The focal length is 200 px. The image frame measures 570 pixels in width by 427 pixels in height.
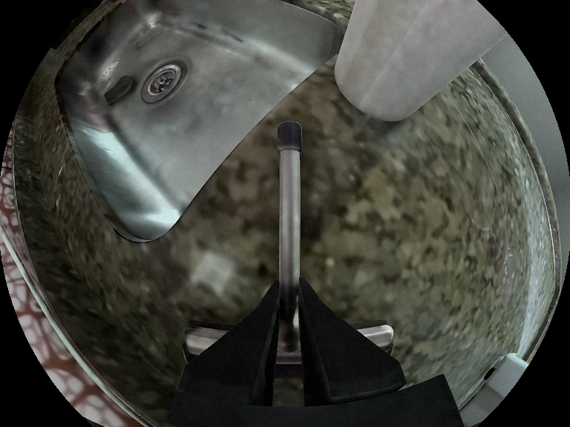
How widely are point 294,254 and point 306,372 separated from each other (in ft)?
0.197

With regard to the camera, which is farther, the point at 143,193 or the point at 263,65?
the point at 263,65

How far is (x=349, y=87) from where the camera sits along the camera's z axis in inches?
4.28

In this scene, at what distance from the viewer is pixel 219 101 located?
25.0 centimetres

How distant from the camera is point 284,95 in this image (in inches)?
9.73

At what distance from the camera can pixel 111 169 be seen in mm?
188

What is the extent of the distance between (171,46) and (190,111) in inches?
8.13

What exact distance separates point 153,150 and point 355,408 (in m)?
0.343

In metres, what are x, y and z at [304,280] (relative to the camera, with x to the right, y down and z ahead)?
(0.010, 0.035, 0.098)

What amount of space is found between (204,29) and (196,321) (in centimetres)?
46.3

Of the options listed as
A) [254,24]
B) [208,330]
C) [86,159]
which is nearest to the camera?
[208,330]

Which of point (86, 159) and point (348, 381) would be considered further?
point (86, 159)

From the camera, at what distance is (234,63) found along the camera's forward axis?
24.9cm

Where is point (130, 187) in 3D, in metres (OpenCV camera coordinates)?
(-0.201, -0.034, 0.201)

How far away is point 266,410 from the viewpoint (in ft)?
0.089

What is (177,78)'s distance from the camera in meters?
0.256

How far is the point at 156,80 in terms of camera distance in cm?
26.2

